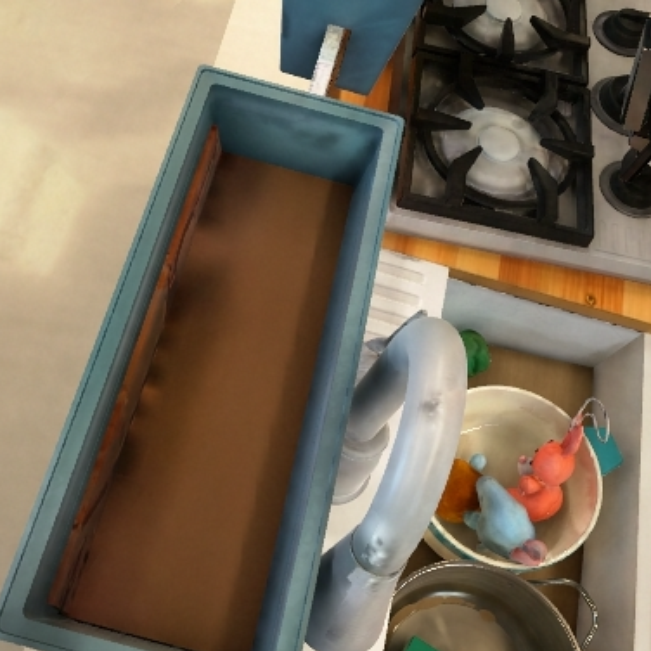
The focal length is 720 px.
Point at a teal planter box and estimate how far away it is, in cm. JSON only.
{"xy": [142, 534], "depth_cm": 29.0}
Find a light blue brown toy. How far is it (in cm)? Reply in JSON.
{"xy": [516, 541], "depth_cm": 46.1}
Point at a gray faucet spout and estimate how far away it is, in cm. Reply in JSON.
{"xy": [418, 352], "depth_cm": 24.2}
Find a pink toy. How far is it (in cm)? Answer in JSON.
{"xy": [544, 466], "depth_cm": 47.9}
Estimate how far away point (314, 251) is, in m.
0.353
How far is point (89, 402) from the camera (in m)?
0.267
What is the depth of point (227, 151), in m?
0.374
